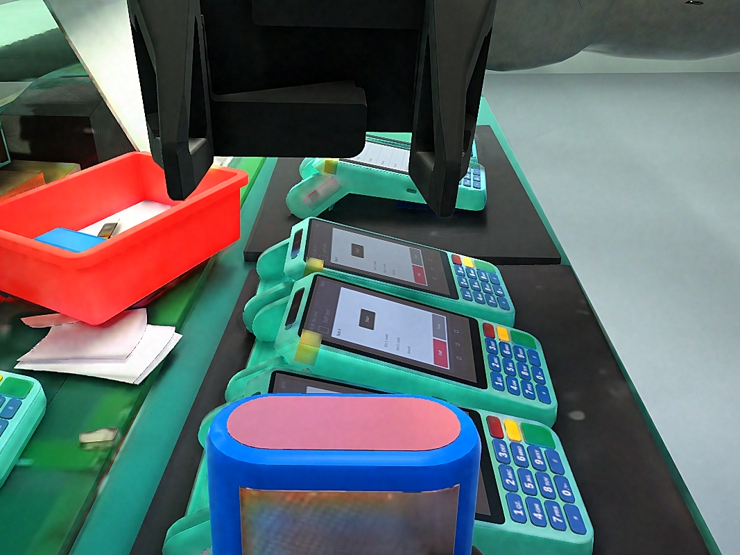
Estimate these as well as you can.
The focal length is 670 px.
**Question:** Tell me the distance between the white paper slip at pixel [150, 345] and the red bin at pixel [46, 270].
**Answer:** A string stretched from the white paper slip at pixel [150, 345] to the red bin at pixel [46, 270] would measure 3.2 in.

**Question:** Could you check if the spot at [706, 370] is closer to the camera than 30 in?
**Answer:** No

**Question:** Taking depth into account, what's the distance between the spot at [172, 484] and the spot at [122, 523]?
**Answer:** The real-world distance between the spot at [172, 484] and the spot at [122, 523] is approximately 1.1 in.

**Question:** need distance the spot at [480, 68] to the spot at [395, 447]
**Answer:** Going straight from the spot at [480, 68] to the spot at [395, 447] covers 6.2 in.

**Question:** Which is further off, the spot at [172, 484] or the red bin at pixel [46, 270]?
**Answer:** Of the spot at [172, 484] and the red bin at pixel [46, 270], the one sitting further away is the red bin at pixel [46, 270].

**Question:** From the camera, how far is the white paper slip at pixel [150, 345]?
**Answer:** The camera sees the white paper slip at pixel [150, 345] at a depth of 16.3 in.

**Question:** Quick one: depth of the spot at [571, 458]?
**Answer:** From where the picture was taken, the spot at [571, 458] is about 13.3 in away.

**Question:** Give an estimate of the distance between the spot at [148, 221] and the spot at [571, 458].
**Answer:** The spot at [148, 221] and the spot at [571, 458] sit about 11.5 in from each other.

